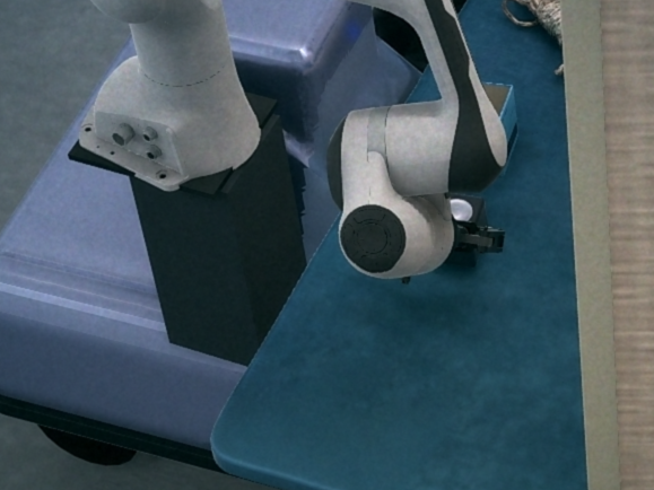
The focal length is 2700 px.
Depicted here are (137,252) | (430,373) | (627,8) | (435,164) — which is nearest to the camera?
(627,8)

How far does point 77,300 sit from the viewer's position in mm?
3600

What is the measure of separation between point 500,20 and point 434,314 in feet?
1.60

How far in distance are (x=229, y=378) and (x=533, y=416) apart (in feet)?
2.27

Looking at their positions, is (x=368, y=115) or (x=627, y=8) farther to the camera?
(x=368, y=115)

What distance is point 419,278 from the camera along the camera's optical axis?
10.155ft

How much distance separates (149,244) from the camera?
11.084 feet

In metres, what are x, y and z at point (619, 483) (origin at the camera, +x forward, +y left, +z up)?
(2.556, -0.276, -0.226)

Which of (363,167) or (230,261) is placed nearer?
(363,167)

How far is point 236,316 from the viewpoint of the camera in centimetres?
340.6

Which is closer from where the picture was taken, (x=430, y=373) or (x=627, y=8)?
(x=627, y=8)

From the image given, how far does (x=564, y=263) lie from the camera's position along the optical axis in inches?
121.44

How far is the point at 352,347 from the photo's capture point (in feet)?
9.96

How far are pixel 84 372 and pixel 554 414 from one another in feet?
3.03

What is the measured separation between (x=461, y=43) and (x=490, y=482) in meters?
0.48

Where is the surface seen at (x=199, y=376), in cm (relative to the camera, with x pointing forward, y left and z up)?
(355.6, 16.8, -17.3)

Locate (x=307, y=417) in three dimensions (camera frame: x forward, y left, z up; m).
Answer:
(2.974, 0.021, -0.189)

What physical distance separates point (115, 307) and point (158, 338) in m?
0.07

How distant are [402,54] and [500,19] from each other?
325 mm

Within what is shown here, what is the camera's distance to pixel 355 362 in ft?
9.91

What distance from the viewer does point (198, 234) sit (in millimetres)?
3315

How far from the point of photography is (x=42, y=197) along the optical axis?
148.12 inches

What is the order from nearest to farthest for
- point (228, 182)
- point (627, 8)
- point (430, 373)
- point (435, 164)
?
point (627, 8)
point (435, 164)
point (430, 373)
point (228, 182)
